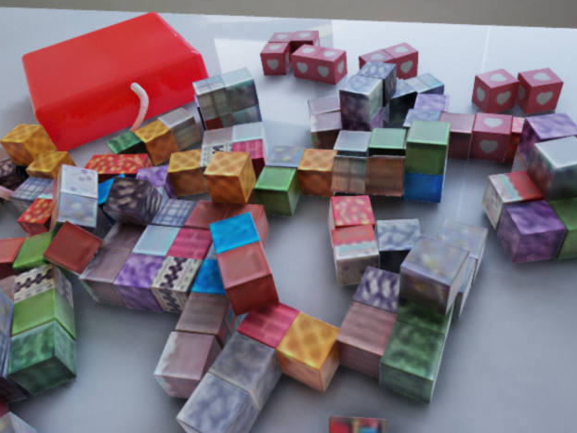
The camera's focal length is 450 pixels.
Distance (the spot at pixel (151,187), the glossy grey cube seen at (565,177)): 20.3 centimeters.
closer one (the spot at pixel (408,331), the spot at pixel (137,159)): The spot at pixel (408,331).
camera-to-glossy grey cube seen at (565,177) distance: 20.7 centimeters.
est. distance the spot at pixel (44,111) to the spot at pixel (408,331): 29.7 centimeters.
direct distance the spot at pixel (227,268)–the spot at pixel (137,159): 13.9 centimeters.
